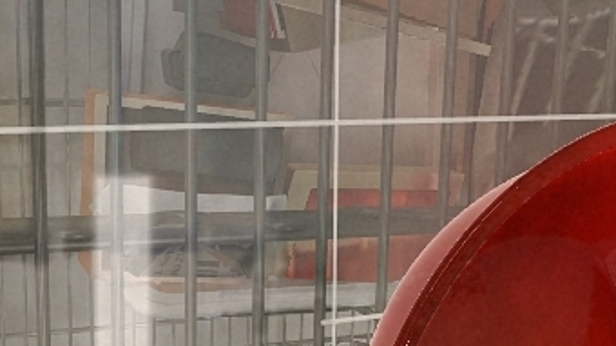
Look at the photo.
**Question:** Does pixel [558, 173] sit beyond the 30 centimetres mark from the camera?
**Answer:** no

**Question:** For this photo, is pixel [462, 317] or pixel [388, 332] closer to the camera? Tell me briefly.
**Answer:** Going with pixel [388, 332].

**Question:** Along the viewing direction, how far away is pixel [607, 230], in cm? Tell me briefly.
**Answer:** Somewhere near 24.3 centimetres.

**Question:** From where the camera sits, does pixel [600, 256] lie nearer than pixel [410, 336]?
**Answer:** no

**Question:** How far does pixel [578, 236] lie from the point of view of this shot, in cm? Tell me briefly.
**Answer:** It's about 24.3 centimetres away.

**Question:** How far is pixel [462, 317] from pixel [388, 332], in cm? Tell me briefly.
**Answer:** The distance is about 5.6 centimetres.

